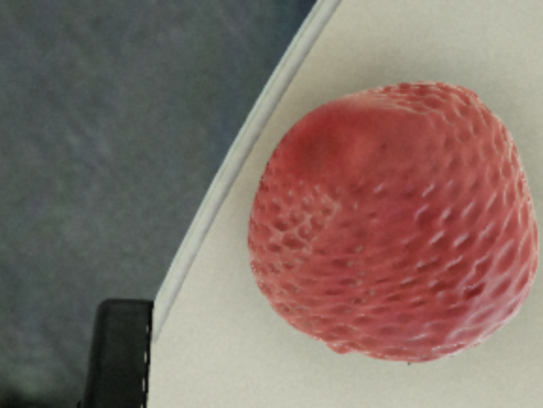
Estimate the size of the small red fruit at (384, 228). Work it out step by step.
True size ≈ 4.3 cm
Endpoints: (250, 262), (529, 193)
Size in the image = √((529 - 250)² + (262 - 193)²) = 287 px
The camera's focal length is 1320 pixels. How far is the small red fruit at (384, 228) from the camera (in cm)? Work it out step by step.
Distance from the camera = focal length · true size / size in the image = 1320 · 4.3 / 287 = 19.8 cm
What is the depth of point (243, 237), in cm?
24.1
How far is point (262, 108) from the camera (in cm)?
23.3
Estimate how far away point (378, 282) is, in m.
0.193
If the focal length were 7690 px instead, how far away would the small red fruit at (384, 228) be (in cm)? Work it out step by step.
Distance from the camera = focal length · true size / size in the image = 7690 · 4.3 / 287 = 115.2 cm
